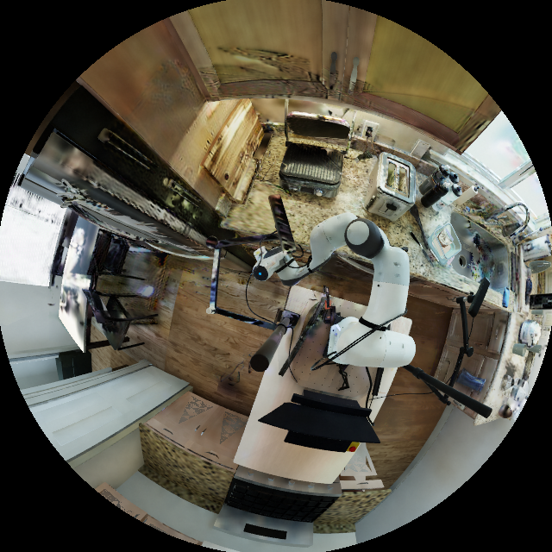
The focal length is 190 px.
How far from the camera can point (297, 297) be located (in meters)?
0.908

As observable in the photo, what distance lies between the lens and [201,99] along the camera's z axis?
0.439m

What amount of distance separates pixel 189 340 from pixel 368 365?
1855 millimetres

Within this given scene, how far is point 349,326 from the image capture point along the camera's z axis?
2.318 ft

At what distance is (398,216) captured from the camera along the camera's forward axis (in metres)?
0.736

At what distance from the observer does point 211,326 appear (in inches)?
71.09

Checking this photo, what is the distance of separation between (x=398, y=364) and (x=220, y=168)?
945 mm

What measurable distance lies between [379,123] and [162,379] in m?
2.698

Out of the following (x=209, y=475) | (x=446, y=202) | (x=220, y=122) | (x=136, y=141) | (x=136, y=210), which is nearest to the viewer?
(x=136, y=141)

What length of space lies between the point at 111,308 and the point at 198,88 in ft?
6.728

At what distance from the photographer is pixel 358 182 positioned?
0.846 m

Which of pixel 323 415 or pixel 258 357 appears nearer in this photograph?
pixel 258 357

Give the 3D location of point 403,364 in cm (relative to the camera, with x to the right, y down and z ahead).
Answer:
(36.8, 25.6, 43.4)

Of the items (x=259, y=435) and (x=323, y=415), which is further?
(x=259, y=435)

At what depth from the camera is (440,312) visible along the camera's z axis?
1503mm

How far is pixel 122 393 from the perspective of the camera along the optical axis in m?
1.097

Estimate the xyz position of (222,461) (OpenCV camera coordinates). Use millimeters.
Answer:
(-373, 1300, 876)
